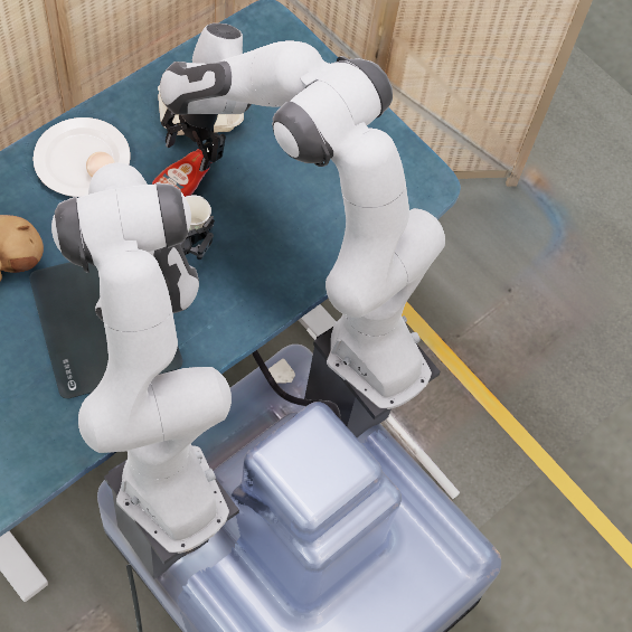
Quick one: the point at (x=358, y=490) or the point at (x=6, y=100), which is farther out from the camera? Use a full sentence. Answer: Of the point at (x=6, y=100) and the point at (x=358, y=490), the one with the larger depth is the point at (x=6, y=100).
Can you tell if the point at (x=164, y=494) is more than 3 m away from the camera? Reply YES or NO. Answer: NO
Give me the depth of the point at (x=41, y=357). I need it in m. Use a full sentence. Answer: The z-distance from the camera to the point at (x=41, y=357) is 2.55 m.
